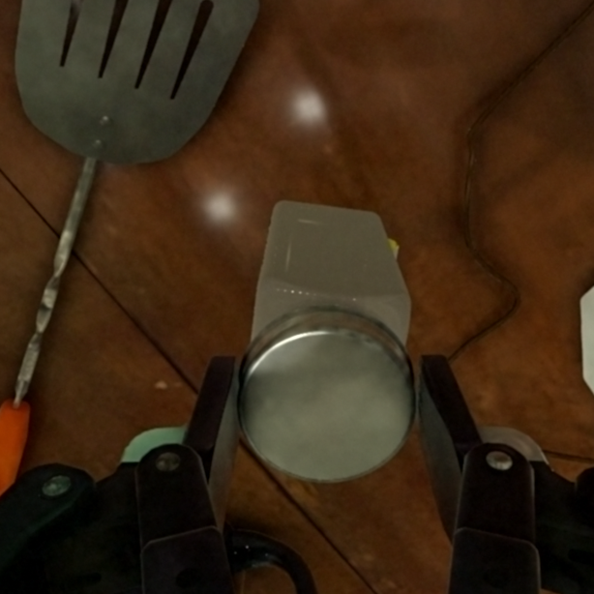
Tell me the distance from the viewpoint to the spatula at (142, 118). Tell me briefly.
Answer: 22.5cm from the camera.
Please estimate how far the round metal lid at (312, 377) lies from the spatula at (142, 118). Tell me briefly.
Answer: Just about 13.0cm.
Let me know the depth of pixel (137, 591). Tell me briefly.
Answer: 26.6cm or so.
At what distance from the camera does the round metal lid at (312, 377) appear? Tell me briefly.
Answer: 14.7cm from the camera.
So how far away from us is pixel (120, 335) in this picture? Tell me briefly.
Answer: 27.9cm, roughly.
As seen in the photo, which lies farther from the camera: pixel (69, 493) or pixel (174, 415)? Tell me briefly.
Answer: Pixel (174, 415).
What is the depth value of pixel (47, 52)? Answer in a sentence.
Answer: It's about 20.4cm away.
Depth estimate for pixel (294, 505), please. Tell me briefly.
Answer: Close to 31.9cm.
